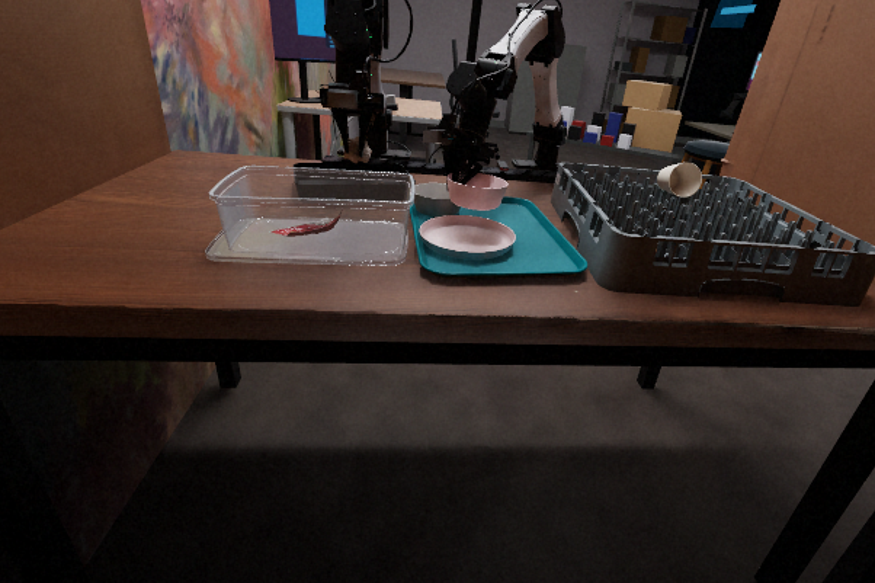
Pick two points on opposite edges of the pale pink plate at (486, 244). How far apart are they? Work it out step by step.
Real span: about 18.2 cm
Edges: (421, 237), (515, 237)
Span in the image = 515 - 421 = 94 px
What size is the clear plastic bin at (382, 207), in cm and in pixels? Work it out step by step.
Real span: about 29.5 cm
Edges: (216, 209), (409, 212)
Span in the image = sqrt((409 - 216)^2 + (212 - 209)^2) = 193 px
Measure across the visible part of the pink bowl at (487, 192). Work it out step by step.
Real span: about 10.6 cm
Edges: (449, 191), (505, 191)
Span in the image = 505 - 449 = 56 px
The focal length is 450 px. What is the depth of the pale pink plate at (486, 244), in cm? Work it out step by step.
Depth = focal length * real span / span in the image = 450 * 18.2 / 94 = 87.1 cm
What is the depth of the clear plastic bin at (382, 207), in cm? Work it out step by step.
Depth = focal length * real span / span in the image = 450 * 29.5 / 193 = 68.8 cm
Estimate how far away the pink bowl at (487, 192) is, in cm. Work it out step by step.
Depth = focal length * real span / span in the image = 450 * 10.6 / 56 = 85.2 cm
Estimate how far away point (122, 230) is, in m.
0.79
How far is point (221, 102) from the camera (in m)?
1.55
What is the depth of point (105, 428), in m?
1.03
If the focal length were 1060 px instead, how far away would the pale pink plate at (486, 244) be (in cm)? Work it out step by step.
Depth = focal length * real span / span in the image = 1060 * 18.2 / 94 = 205.2 cm
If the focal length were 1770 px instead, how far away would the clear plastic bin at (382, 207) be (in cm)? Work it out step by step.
Depth = focal length * real span / span in the image = 1770 * 29.5 / 193 = 270.5 cm
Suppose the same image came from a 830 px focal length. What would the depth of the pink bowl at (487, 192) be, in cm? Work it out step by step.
Depth = focal length * real span / span in the image = 830 * 10.6 / 56 = 157.1 cm
